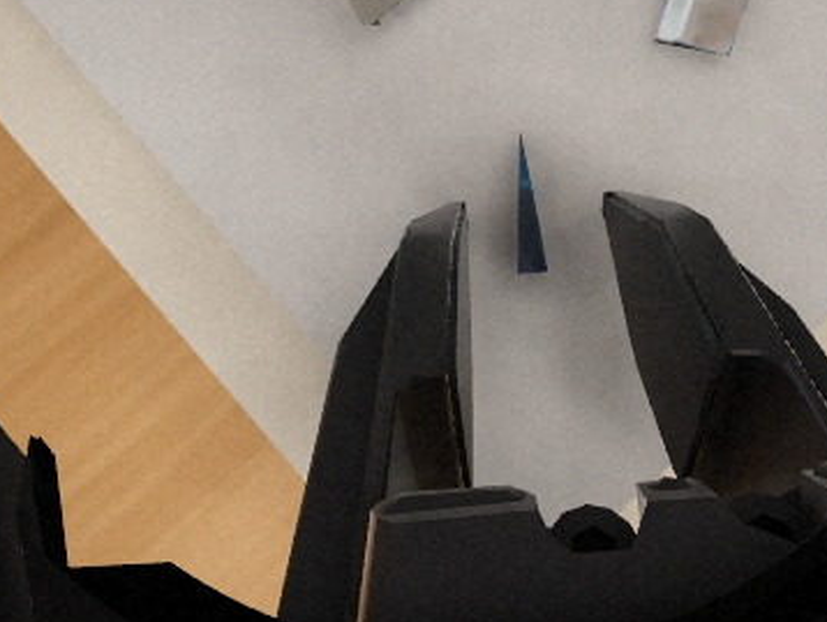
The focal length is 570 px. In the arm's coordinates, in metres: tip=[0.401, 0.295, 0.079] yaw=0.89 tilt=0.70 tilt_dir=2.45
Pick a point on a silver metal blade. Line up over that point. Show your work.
Silver metal blade: at (703, 8)
Spot straight below the gripper: (527, 216)
Gap right in the picture ≈ 0.045 m
Gap up in the picture ≈ 0.047 m
Picture right, in the arm's axes = (cos(yaw), sin(yaw)) = (cos(0.89), sin(0.89)) = (0.629, 0.777)
Picture up, in the arm's axes = (-sin(yaw), cos(yaw)) = (-0.777, 0.629)
Move = gap right · picture right + gap up · picture up = 0.045 · (0.629, 0.777) + 0.047 · (-0.777, 0.629) = (-0.008, 0.065) m
Target = tip + move = (0.401, 0.295) + (-0.008, 0.065) = (0.393, 0.360) m
Distance to move = √((-0.008)² + 0.065²) = 0.065 m
Lined up already (within 0.02 m)? 0.065 ≥ 0.02, so no
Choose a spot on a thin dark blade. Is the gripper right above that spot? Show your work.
Thin dark blade: at (527, 239)
Spot straight below the gripper: (527, 216)
Gap right in the picture ≈ 0.000 m
Gap up in the picture ≈ -0.005 m
Picture right, in the arm's axes = (cos(yaw), sin(yaw)) = (cos(0.89), sin(0.89)) = (0.629, 0.777)
Picture up, in the arm's axes = (-sin(yaw), cos(yaw)) = (-0.777, 0.629)
Move = gap right · picture right + gap up · picture up = 0.000 · (0.629, 0.777) + (-0.005) · (-0.777, 0.629) = (0.004, -0.003) m
Target = tip + move = (0.401, 0.295) + (0.004, -0.003) = (0.405, 0.292) m
Distance to move = √(0.004² + (-0.003)²) = 0.005 m
Lined up (within 0.02 m)? 0.005 < 0.02, so yes
